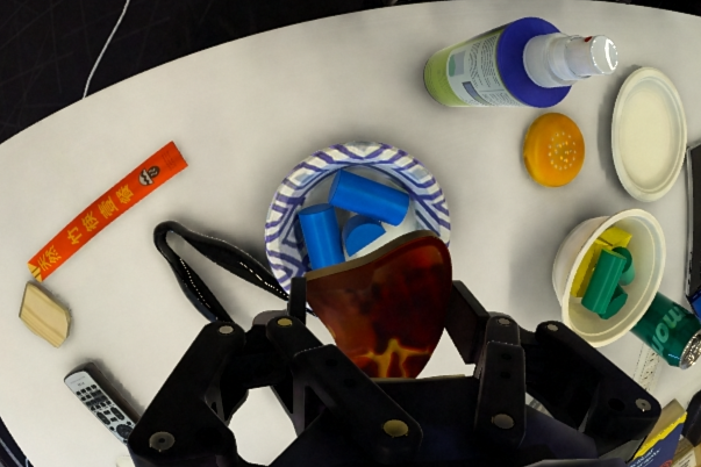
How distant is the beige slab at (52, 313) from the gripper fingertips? approx. 14.3 inches
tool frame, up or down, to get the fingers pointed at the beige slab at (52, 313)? down
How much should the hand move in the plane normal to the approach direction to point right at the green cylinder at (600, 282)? right 9.7 inches, down 2.2 inches
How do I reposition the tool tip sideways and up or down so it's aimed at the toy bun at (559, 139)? right 7.7 inches, up 2.8 inches
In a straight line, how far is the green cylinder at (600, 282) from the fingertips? approx. 10.8 inches
